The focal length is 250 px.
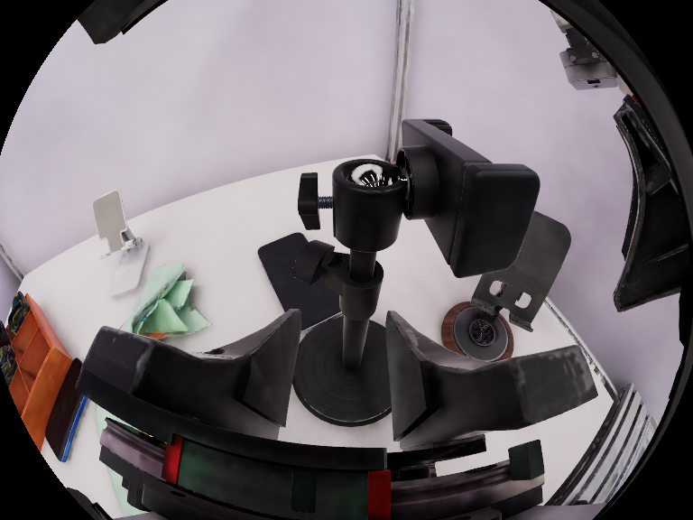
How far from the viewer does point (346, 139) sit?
0.565 m

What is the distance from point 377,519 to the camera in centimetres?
1.7

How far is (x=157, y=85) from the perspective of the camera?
0.961 feet

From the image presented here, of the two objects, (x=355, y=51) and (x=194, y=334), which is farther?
(x=355, y=51)

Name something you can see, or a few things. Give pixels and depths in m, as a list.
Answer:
- black phone stand (436, 164): 0.073 m
- green cloth (170, 313): 0.224 m

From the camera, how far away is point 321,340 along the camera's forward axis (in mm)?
228

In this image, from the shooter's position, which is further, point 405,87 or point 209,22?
point 405,87

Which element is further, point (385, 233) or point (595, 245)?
point (595, 245)

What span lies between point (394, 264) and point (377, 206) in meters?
0.255

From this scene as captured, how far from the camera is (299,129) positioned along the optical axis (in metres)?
0.500

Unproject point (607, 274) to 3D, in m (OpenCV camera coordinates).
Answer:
(0.371, 0.021, 0.213)

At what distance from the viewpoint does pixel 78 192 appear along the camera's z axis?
31.5 cm

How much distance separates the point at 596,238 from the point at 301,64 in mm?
603

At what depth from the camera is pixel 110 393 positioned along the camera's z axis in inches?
0.94

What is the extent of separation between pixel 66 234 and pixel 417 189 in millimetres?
789

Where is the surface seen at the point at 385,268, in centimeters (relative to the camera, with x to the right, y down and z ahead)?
(5.1, 1.1, 32.1)

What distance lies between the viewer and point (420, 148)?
0.076 meters

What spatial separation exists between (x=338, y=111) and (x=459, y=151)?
54.5 cm
